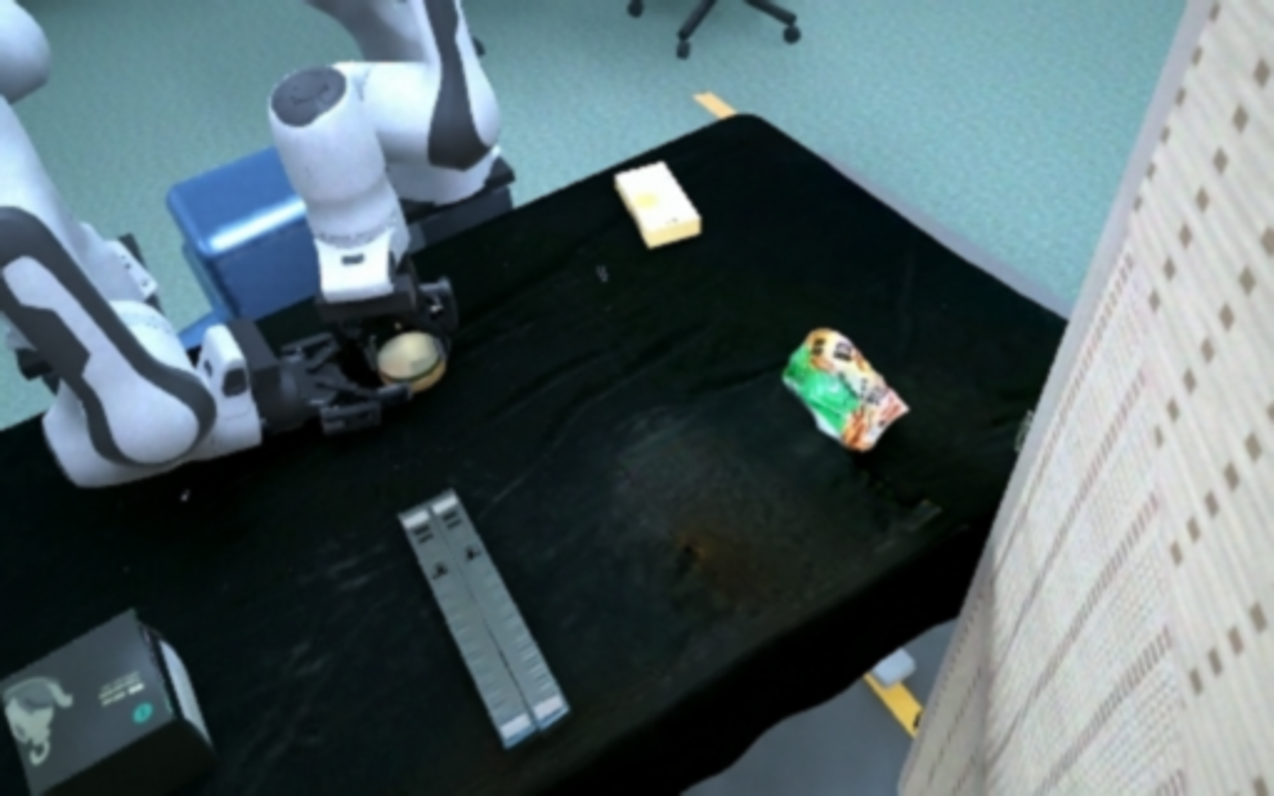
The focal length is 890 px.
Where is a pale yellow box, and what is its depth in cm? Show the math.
Position in the image: (645, 202)
Edges: (632, 217), (681, 190)
Size in pixels = sqrt((681 - 632)^2 + (217 - 190)^2) = 56 px
Physical size: about 7.8 cm
Distance = focal length * physical size / size in pixels = 890 * 7.8 / 56 = 124.0 cm
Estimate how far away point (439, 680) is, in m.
0.788
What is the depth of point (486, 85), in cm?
85.9
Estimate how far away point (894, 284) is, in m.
1.080
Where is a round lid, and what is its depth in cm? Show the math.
Position in the image: (404, 364)
Edges: (378, 358), (440, 358)
Size in pixels = 440 - 378 = 62 px
Physical size: about 7.3 cm
Distance = focal length * physical size / size in pixels = 890 * 7.3 / 62 = 104.8 cm
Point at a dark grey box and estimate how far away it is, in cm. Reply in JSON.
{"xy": [135, 720], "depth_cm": 68.7}
